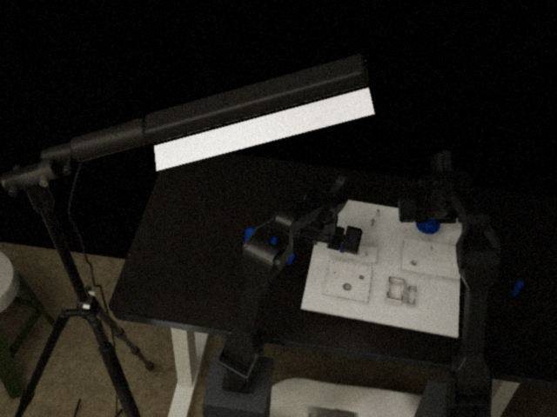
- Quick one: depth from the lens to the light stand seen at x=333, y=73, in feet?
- 4 ft
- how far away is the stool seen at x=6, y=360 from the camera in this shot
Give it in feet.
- 8 ft
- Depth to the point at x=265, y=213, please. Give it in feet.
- 7 ft
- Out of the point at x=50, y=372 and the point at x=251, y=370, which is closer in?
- the point at x=251, y=370
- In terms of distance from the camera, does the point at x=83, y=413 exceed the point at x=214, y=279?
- yes
